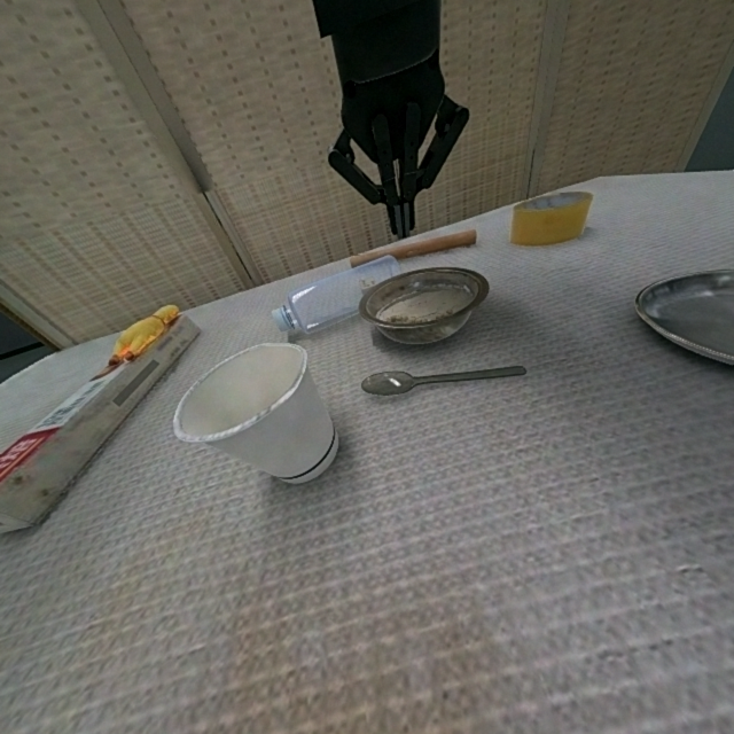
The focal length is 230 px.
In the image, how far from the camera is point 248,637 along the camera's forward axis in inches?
4.38

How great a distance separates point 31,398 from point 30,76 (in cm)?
52.6

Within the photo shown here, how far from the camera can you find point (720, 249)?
0.246 metres

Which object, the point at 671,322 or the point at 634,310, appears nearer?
the point at 671,322

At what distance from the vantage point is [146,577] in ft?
0.465

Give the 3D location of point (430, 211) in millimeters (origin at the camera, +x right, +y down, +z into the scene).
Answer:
(197, -481, 725)

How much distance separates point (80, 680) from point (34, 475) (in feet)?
0.558

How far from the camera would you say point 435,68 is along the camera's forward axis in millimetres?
173

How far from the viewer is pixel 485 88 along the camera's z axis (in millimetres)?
605

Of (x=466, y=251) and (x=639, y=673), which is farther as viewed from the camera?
(x=466, y=251)

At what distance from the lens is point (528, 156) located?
0.727 m

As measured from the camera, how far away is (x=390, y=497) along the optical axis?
0.142 m

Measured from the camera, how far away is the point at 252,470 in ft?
0.592

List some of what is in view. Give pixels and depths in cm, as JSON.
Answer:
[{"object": "brown rod", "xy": [399, 254], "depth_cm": 45.2}, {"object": "steel bowl", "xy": [382, 301], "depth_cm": 29.6}, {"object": "white paper cup", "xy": [301, 438], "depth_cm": 13.4}, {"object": "translucent blue bottle", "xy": [346, 288], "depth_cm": 29.5}, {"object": "yellow rubber chicken", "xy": [149, 332], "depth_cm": 32.3}, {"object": "smoky clear spoon", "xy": [401, 385], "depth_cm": 20.6}]

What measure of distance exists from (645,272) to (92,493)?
0.573 metres

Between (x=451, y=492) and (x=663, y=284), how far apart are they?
0.884ft

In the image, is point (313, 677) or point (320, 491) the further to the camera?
point (320, 491)

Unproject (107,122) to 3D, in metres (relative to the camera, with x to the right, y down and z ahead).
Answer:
(-0.479, -0.452, 0.432)
